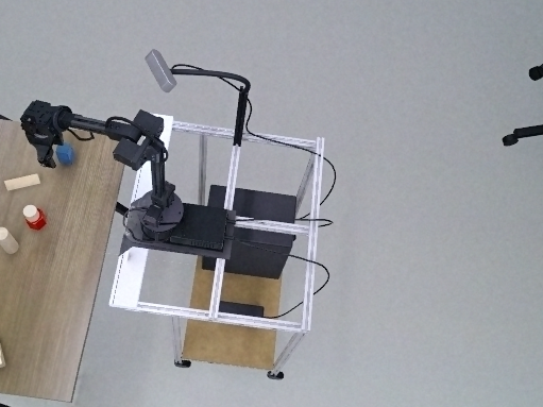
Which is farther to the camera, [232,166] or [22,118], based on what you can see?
[232,166]

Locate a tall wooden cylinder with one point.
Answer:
(2, 233)

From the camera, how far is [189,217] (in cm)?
144.3

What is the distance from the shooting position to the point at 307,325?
4.715ft

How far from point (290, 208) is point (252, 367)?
50.0 cm

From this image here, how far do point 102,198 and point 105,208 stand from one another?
0.029m

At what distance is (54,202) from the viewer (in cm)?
146.8

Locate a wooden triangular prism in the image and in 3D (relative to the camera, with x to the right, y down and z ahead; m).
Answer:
(28, 180), at (-0.566, -0.054, 1.468)

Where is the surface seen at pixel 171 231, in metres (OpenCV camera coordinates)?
(-0.223, 0.062, 1.420)

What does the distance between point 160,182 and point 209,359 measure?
0.824m

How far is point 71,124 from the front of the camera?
1199 mm

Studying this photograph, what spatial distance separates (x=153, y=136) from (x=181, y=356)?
960mm

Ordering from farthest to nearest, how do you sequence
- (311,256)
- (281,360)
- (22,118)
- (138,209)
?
1. (281,360)
2. (311,256)
3. (138,209)
4. (22,118)

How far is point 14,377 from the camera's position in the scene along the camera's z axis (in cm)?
130.2

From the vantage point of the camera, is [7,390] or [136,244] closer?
[7,390]

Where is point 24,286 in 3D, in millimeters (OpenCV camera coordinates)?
(-540, 182, 1381)

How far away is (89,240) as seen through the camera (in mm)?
1440

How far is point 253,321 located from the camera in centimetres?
144.8

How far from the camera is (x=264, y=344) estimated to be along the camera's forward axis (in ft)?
6.361
